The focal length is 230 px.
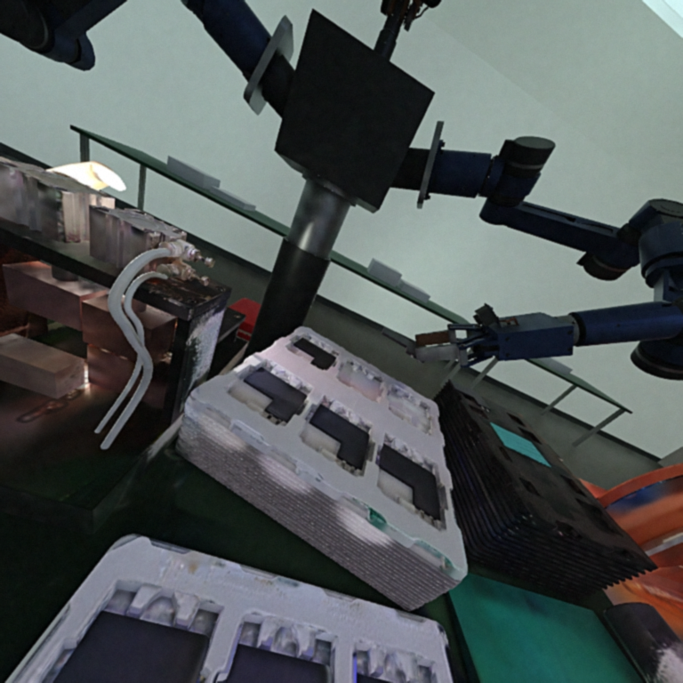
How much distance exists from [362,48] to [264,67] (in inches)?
8.11

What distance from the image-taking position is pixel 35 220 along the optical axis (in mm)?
175

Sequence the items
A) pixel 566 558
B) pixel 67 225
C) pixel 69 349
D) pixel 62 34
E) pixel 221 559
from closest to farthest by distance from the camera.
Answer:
pixel 67 225 → pixel 221 559 → pixel 69 349 → pixel 566 558 → pixel 62 34

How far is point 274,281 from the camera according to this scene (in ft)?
2.340

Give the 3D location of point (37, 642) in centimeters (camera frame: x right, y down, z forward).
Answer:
(-19.2, 19.1, 14.5)

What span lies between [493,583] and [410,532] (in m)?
0.213

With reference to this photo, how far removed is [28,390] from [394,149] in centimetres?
72.7

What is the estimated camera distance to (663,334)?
274 mm

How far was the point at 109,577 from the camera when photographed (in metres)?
0.169

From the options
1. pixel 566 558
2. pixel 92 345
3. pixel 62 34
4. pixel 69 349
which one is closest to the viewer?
pixel 92 345

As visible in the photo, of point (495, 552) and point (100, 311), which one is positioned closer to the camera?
point (100, 311)

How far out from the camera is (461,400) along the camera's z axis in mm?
459

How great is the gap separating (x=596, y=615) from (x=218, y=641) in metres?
0.520

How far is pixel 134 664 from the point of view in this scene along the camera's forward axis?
5.88 inches

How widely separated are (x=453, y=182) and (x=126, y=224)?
67.5cm

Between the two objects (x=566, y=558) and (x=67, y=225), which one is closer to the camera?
(x=67, y=225)

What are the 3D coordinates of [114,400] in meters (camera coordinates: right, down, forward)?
(-0.245, 0.064, 0.247)

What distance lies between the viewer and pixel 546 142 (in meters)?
0.504

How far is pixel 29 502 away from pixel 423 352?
1.359ft

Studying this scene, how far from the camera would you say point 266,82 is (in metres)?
0.521

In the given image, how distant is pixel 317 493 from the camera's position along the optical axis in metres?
0.227

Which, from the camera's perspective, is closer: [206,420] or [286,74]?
[206,420]

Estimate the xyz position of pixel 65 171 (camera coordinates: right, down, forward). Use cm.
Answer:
(-25.7, -15.9, 21.3)
